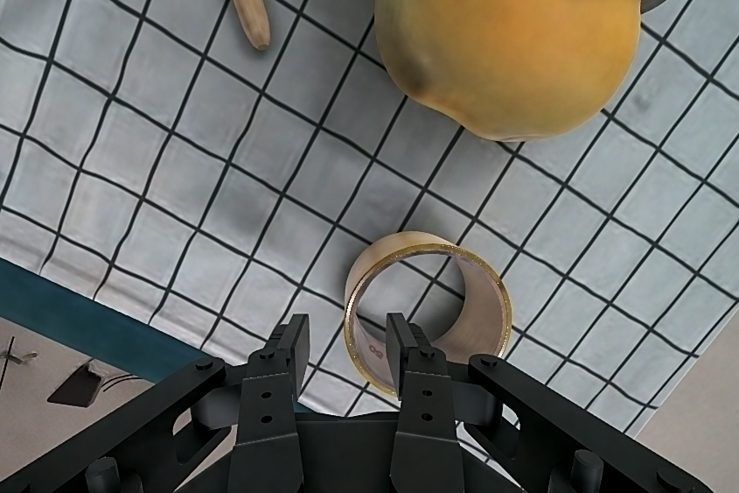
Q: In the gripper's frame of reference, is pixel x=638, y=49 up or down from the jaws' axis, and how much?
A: 146 mm up
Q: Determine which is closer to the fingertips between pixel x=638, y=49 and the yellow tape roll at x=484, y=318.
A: The yellow tape roll at x=484, y=318
